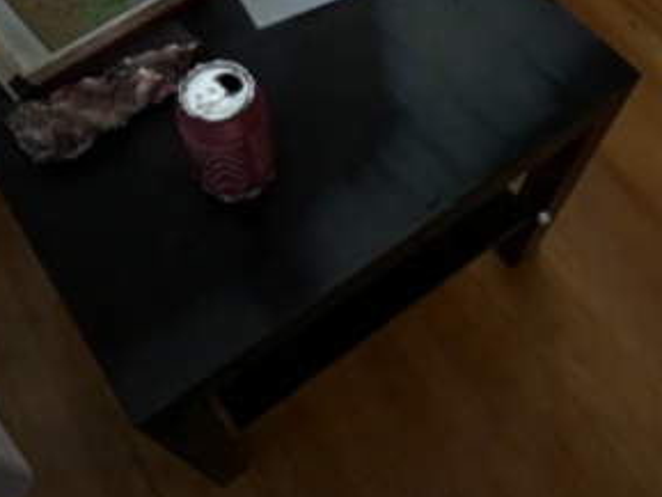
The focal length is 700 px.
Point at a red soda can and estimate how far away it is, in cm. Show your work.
Pixel: (234, 120)
Edges: (186, 138), (267, 124)
Apparent span = sqrt((267 - 186)**2 + (138 - 124)**2) = 82 px
Physical span ~ 6.1 cm
Depth = focal length * physical span / apparent span = 700 * 6.1 / 82 = 52.1 cm
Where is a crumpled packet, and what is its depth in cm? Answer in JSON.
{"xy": [53, 138], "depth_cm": 59.7}
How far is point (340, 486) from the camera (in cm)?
91.5
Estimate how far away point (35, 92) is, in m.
0.652
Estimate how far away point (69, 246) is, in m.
0.578
